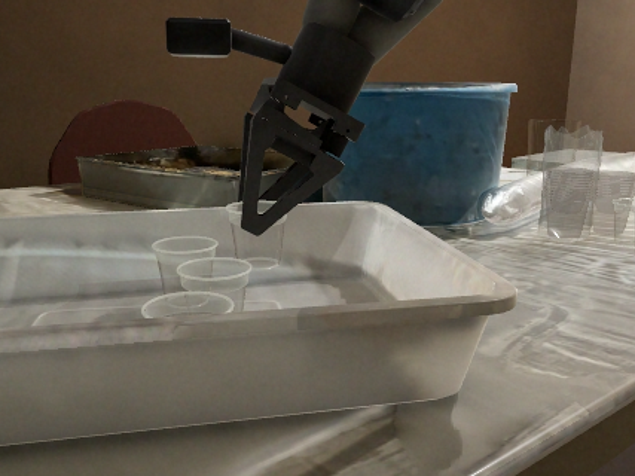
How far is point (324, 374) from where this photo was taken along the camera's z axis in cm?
29.0

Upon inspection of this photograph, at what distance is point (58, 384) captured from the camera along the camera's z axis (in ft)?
0.85

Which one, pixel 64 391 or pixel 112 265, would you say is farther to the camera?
pixel 112 265

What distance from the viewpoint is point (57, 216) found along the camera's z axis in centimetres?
46.0

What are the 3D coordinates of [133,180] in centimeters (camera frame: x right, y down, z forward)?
(-24.8, -7.7, 82.3)

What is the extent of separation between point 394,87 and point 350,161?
104 millimetres

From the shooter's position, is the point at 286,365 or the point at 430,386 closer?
the point at 286,365

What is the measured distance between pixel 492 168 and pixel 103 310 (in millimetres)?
489

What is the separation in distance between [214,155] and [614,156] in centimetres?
68.4

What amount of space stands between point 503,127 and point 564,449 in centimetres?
51.4

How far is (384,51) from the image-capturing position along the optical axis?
42.5cm

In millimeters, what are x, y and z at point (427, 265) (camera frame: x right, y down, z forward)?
(70, 17, 392)

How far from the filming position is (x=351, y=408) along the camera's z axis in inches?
12.15

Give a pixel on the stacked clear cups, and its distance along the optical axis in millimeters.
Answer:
(576, 179), 622 millimeters

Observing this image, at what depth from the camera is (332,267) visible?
518 mm

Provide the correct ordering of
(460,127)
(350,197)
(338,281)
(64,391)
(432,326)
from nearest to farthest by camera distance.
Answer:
(64,391) < (432,326) < (338,281) < (460,127) < (350,197)

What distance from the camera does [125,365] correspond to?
264 millimetres

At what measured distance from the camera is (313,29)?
16.24 inches
